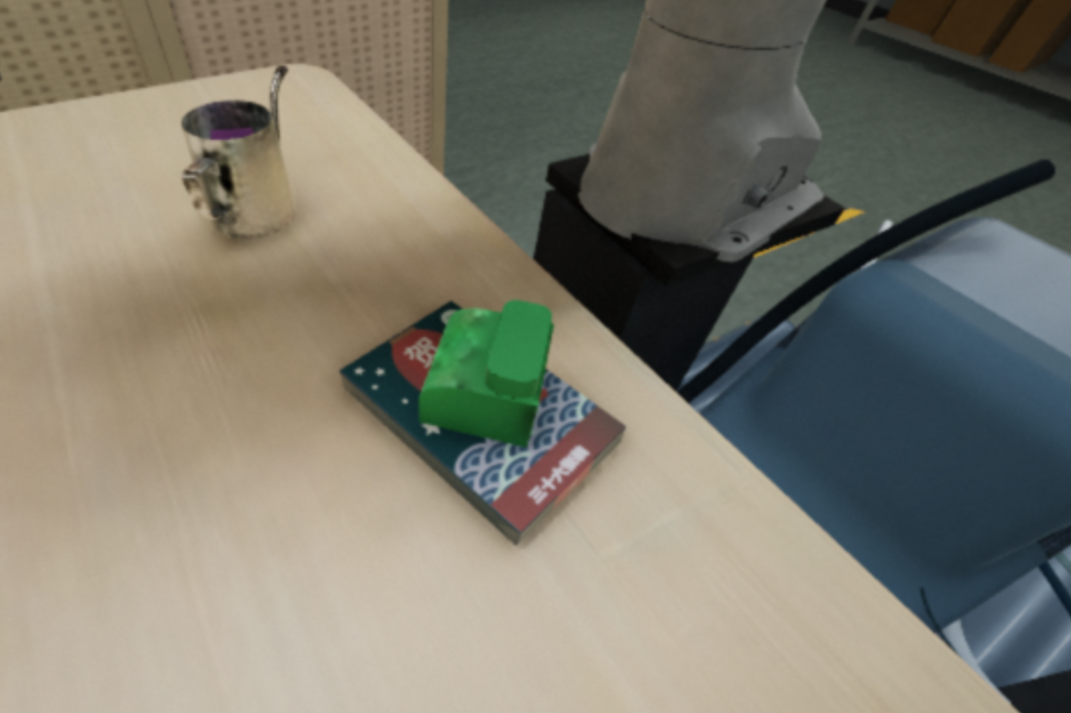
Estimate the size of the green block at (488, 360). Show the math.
Actual span ≈ 7.3 cm
Edges: (471, 435), (500, 311)
Apparent span = √((500 − 471)² + (435 − 311)²) = 127 px
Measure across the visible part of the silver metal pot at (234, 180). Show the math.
Actual span ≈ 10.5 cm
Edges: (233, 100), (241, 239)
Apparent span = √((241 − 233)² + (239 − 100)²) = 139 px
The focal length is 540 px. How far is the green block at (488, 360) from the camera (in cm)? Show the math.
Distance = focal length × actual span ÷ apparent span = 540 × 7.3 ÷ 127 = 31.0 cm
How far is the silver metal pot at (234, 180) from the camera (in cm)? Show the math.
Distance = focal length × actual span ÷ apparent span = 540 × 10.5 ÷ 139 = 40.8 cm
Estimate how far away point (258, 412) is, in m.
0.329
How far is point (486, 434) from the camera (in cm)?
29.9
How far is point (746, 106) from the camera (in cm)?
36.8
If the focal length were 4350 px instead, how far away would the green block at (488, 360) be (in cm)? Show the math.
Distance = focal length × actual span ÷ apparent span = 4350 × 7.3 ÷ 127 = 250.0 cm
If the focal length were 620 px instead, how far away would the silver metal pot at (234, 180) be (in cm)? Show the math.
Distance = focal length × actual span ÷ apparent span = 620 × 10.5 ÷ 139 = 46.8 cm
